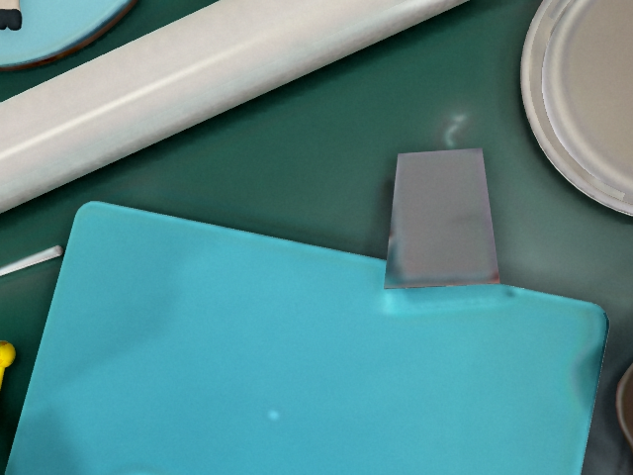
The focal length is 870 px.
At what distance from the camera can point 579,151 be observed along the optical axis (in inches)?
8.41

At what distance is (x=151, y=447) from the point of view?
0.686 ft

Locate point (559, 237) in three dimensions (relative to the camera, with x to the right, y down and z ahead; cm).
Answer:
(5.9, 0.0, 21.4)

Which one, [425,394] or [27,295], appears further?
[27,295]

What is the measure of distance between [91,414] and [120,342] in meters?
0.018

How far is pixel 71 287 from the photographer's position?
219mm

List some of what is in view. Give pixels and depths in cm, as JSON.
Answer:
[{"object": "thin white stick", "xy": [27, 260], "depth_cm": 22.9}]

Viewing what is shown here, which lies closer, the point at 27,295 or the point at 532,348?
the point at 532,348

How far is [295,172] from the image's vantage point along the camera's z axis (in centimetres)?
22.6

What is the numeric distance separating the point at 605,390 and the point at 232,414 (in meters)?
0.088

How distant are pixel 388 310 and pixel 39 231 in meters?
0.097

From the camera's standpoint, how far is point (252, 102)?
0.759 feet

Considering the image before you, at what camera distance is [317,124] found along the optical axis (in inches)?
8.97

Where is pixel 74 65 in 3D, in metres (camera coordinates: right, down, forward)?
(-0.067, -0.047, 0.241)

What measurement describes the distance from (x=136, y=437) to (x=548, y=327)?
10.1 cm

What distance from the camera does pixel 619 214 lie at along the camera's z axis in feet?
0.697

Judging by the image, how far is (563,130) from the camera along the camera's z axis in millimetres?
215

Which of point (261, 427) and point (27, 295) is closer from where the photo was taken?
point (261, 427)
